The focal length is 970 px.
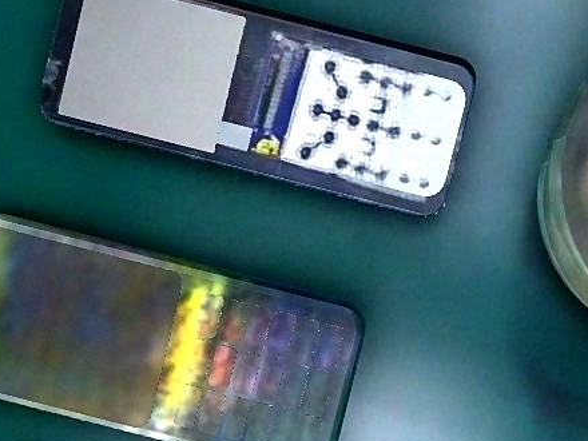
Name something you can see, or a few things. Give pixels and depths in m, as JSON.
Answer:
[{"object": "phone assembly", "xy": [253, 110], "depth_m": 0.304}]

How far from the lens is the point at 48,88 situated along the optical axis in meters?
0.313

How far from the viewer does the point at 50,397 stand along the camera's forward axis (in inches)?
12.26

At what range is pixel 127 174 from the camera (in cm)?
32.0

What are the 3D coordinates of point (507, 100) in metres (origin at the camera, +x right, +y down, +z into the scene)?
(0.067, -0.038, 0.302)

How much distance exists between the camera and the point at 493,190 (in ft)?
0.996

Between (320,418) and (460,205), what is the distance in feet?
0.262

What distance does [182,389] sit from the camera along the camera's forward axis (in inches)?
12.02

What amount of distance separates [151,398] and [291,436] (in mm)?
45

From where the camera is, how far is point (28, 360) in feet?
1.023

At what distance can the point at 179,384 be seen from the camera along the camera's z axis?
0.306 meters

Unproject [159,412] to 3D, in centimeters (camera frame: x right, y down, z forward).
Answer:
(-4.1, 5.9, 30.7)

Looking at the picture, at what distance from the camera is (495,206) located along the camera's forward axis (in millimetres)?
304
